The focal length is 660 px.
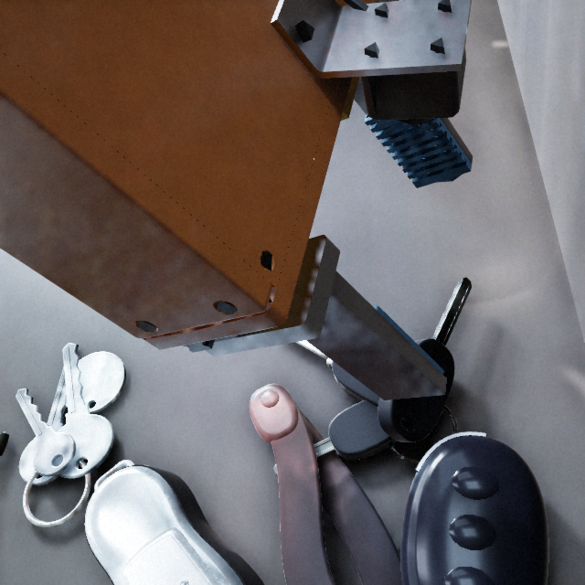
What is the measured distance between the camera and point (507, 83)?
35.6 cm

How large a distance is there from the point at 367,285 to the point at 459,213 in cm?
5.7

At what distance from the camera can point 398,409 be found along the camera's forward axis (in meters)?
0.244

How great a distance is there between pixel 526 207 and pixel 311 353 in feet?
0.398

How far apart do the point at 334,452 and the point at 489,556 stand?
7.2 centimetres

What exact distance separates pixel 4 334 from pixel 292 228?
25.0 centimetres

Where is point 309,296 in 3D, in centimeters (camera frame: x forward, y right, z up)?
(15.4, 0.4, -0.1)

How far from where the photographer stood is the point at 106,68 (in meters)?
0.115

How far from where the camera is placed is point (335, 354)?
0.201 m

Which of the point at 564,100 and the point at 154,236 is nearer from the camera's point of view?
the point at 154,236

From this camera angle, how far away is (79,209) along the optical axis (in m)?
0.120

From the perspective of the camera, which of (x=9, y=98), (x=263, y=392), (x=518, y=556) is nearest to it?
(x=9, y=98)

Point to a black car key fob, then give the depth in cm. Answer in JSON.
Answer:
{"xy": [474, 512], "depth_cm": 21.5}

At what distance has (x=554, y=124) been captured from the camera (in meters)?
0.271

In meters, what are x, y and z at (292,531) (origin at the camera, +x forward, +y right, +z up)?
(0.237, 0.000, -0.086)

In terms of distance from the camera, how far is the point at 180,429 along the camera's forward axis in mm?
286

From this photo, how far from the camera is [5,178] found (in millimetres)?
117

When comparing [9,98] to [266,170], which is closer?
[9,98]
